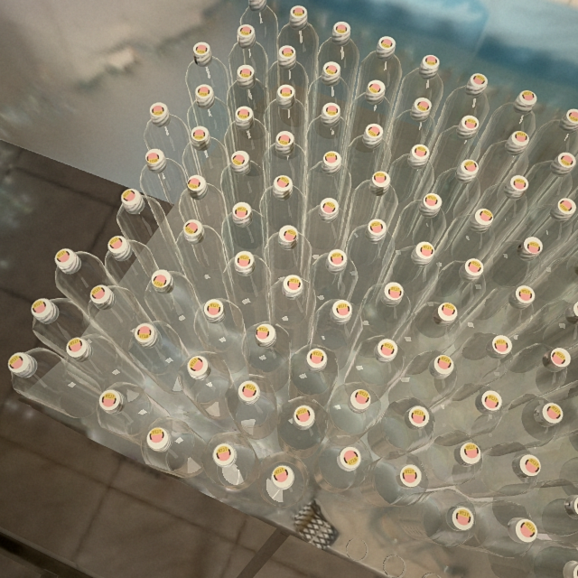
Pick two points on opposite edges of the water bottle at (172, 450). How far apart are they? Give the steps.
Actual span ≈ 6.8 cm
Endpoints: (166, 472), (182, 420)
Apparent span = √((182 - 166)² + (472 - 420)²) = 54 px
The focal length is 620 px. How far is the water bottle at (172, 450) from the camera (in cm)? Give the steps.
Distance = focal length × actual span / apparent span = 620 × 6.8 / 54 = 78.1 cm
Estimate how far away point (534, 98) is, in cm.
92.5
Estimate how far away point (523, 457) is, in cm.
76.1
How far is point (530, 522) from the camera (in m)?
0.730
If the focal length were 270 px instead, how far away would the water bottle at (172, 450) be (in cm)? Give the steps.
Distance = focal length × actual span / apparent span = 270 × 6.8 / 54 = 34.0 cm
